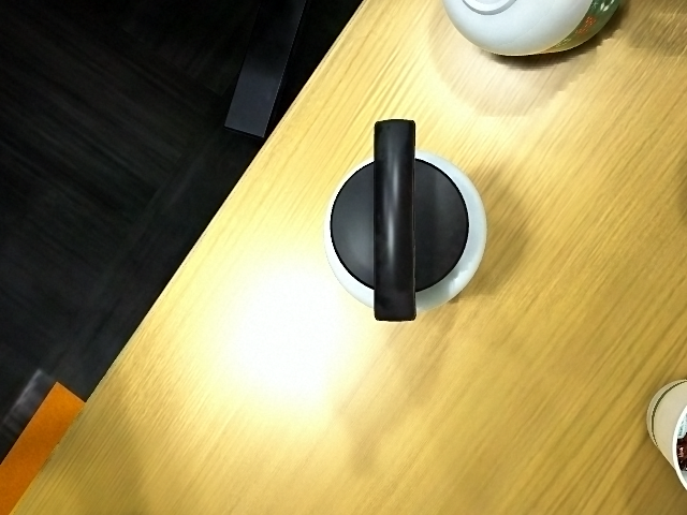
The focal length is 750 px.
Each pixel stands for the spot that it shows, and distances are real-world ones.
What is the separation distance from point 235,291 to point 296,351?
0.071m

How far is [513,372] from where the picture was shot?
1.931ft

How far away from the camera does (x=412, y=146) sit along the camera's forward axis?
32.8 centimetres

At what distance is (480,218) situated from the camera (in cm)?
39.8

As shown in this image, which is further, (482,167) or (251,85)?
(251,85)

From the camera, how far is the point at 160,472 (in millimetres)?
617

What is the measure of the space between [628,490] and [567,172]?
0.250 meters

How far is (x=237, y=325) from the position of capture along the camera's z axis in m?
0.616

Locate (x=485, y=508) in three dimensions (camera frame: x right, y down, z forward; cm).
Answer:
(11.1, 19.6, 58.5)

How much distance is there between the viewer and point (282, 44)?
128.5 centimetres

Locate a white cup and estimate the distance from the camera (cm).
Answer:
(671, 415), 50.0 cm

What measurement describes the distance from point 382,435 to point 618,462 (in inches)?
7.17

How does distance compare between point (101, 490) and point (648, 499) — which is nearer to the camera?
point (648, 499)

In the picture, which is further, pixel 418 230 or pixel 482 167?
pixel 482 167

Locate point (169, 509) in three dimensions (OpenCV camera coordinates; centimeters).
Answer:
(-14.3, 20.6, 61.5)

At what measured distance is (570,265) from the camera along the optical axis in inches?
23.15

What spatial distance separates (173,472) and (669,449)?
14.89 inches

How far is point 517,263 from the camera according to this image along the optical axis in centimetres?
59.3
